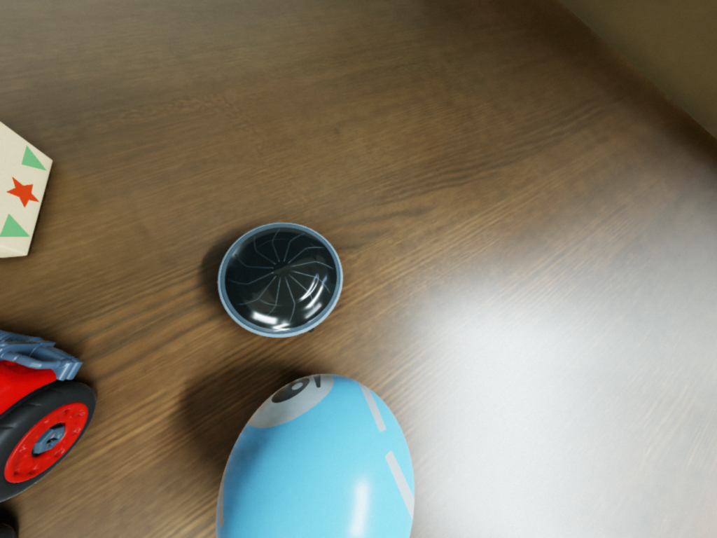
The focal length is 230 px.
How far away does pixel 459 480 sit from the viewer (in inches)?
4.37

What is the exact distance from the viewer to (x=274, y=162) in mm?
150

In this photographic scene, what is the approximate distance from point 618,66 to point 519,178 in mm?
269

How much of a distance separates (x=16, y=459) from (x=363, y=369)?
4.55 inches

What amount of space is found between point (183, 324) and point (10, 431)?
51 millimetres

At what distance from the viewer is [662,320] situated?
0.165 metres

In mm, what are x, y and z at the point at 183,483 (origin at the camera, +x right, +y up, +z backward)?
(-70, -86, -94)

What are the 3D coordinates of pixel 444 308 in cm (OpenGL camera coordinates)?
(5.1, -2.3, -13.8)

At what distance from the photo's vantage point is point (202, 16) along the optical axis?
0.181 m

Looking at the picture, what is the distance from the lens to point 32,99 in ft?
0.441

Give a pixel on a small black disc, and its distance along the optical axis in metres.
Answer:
(260,277), 0.093 metres

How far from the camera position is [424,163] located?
173 millimetres

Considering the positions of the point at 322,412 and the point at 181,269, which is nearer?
the point at 322,412

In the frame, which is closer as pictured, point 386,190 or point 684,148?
point 386,190

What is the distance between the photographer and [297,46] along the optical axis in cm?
18.9

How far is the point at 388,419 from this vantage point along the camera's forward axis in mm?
74

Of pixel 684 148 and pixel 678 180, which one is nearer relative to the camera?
pixel 678 180

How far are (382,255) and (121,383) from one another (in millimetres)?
137
